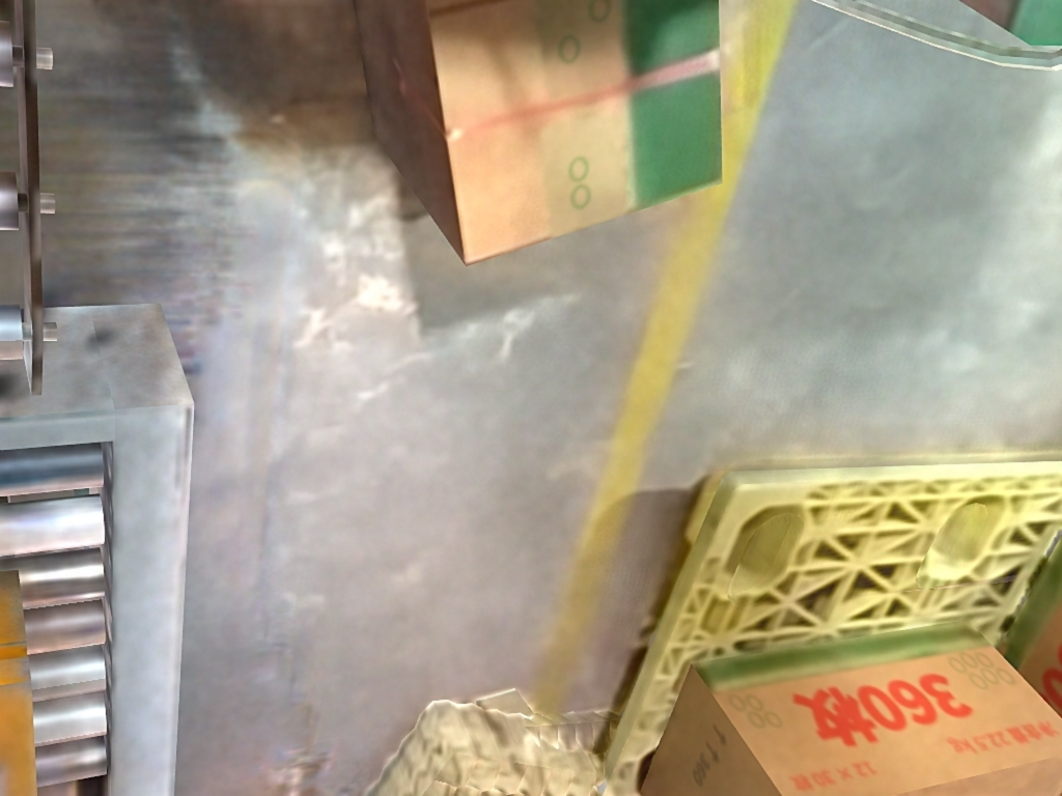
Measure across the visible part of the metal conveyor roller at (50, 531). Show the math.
Actual size ≈ 2.8 cm
Opposite edges: (47, 498), (53, 550)
Apparent size = √((53 - 47)² + (550 - 498)²) = 52 px
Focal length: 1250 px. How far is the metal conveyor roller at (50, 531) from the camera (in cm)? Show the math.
Distance from the camera = focal length × actual size / apparent size = 1250 × 2.8 / 52 = 67.3 cm
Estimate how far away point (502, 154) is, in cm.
114.5
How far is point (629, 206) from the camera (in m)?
1.24
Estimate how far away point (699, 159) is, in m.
1.24
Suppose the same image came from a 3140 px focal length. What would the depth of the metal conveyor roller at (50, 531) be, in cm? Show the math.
Distance from the camera = focal length × actual size / apparent size = 3140 × 2.8 / 52 = 169.1 cm
